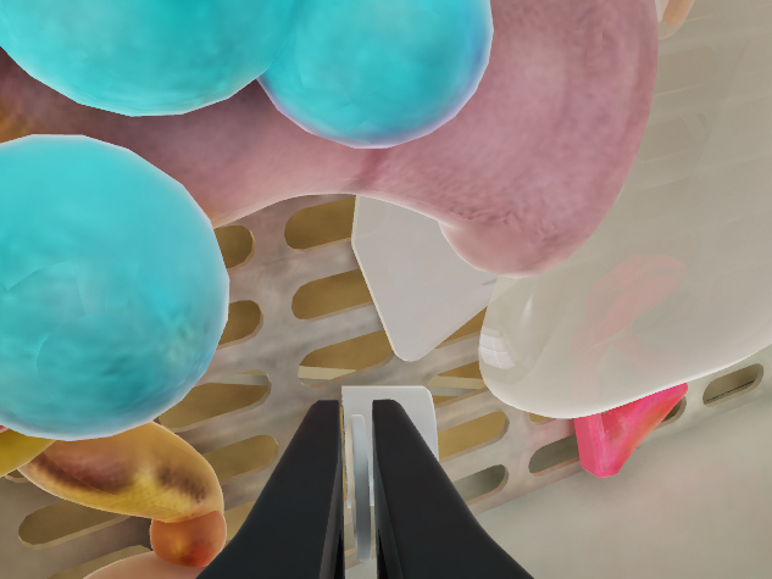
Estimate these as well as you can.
Tell me the sideways distance I'd have to cover to line up with point column 623, row 571. 2.4 in to the right or so.
How far past the fingertips, in the pointing direction, is point column 486, row 201? 1.2 in or so.
What is the projected distance from the fingertips to point column 623, row 571 along the approach direction? Estimated 1.8 in.
From the jaws, how far left or right is point column 486, row 201? Roughly 0.7 in to the right.
